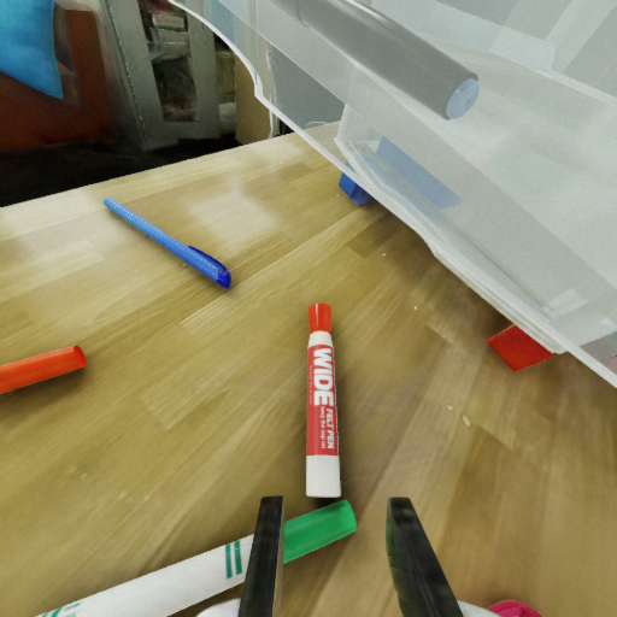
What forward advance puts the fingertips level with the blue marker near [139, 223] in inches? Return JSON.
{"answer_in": 5.5}

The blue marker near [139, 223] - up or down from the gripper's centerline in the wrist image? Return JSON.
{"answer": "up"}

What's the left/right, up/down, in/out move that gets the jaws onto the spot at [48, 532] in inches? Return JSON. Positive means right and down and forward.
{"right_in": -4.8, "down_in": 1.1, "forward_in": 0.8}

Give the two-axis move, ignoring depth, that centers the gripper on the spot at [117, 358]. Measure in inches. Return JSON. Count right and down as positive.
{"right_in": -4.9, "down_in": -1.2}

